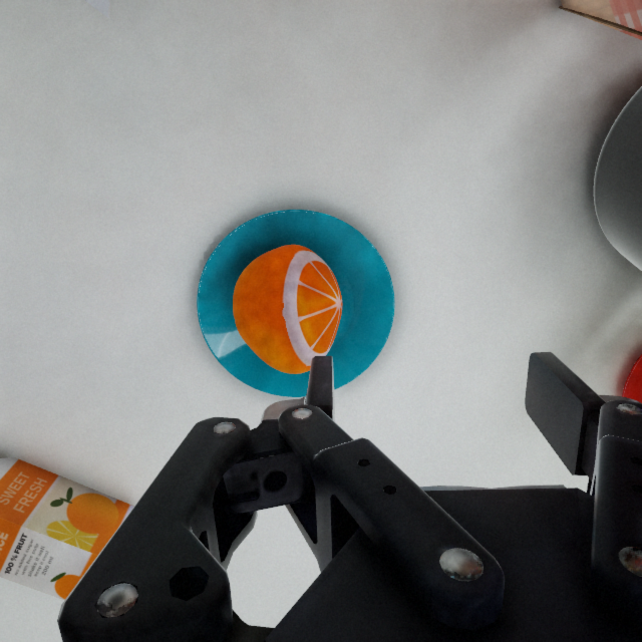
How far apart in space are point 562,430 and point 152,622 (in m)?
0.115

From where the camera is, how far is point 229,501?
4.57 inches

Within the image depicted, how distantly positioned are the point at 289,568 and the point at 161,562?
26.7cm

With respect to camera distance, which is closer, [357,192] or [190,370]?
[357,192]

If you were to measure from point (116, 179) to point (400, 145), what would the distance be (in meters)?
0.135

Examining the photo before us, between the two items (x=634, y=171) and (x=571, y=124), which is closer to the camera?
(x=634, y=171)

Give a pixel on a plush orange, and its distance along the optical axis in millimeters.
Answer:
(293, 297), 201 millimeters

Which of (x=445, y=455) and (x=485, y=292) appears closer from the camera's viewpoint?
(x=485, y=292)

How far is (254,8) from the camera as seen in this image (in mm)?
211

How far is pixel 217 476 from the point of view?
102 millimetres

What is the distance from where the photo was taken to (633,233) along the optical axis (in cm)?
20.3

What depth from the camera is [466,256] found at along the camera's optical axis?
0.251 metres

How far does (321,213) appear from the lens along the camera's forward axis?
232 millimetres

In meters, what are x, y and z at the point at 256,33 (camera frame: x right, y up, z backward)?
(-0.028, 0.125, -0.214)

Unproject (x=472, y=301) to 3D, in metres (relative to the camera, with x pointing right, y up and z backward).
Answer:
(0.080, 0.010, -0.259)

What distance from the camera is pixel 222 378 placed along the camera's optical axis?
0.269 m

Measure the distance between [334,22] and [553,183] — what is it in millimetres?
126

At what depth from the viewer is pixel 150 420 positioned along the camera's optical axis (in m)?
0.277
